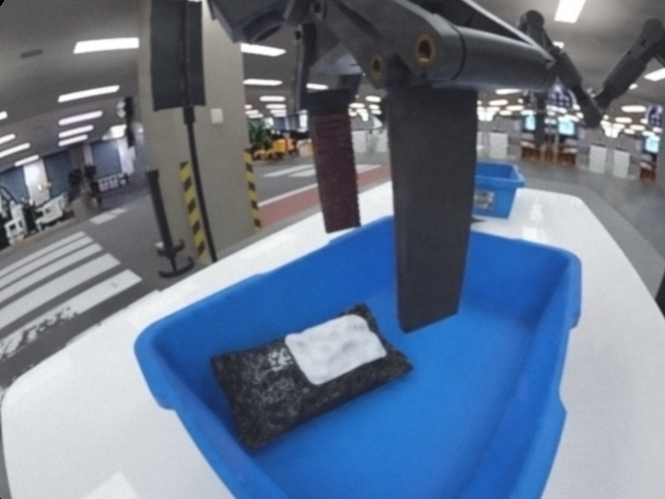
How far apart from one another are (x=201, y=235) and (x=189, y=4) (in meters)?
1.442

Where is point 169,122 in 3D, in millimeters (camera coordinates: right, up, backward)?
(-1065, 815, -1585)

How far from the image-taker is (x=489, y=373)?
0.196 metres

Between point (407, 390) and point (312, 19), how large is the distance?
23.6 cm

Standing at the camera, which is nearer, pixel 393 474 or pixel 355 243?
pixel 393 474

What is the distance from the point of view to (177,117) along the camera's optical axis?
1.561 meters

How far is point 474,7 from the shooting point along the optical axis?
0.168ft

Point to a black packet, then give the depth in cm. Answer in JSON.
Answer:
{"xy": [349, 362], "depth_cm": 19.8}

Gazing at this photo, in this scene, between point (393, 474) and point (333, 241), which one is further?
point (333, 241)

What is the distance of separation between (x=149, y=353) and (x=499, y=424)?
0.223 m

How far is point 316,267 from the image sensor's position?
10.34 inches

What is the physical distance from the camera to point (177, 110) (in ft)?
5.076

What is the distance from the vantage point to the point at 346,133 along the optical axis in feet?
0.512

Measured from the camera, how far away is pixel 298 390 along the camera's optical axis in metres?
0.176

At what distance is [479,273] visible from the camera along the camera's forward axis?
0.278 metres

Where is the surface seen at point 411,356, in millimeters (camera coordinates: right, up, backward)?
(66, -90, -230)

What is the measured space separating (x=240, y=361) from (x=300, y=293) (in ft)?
0.267

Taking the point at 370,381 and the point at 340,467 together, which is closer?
the point at 340,467
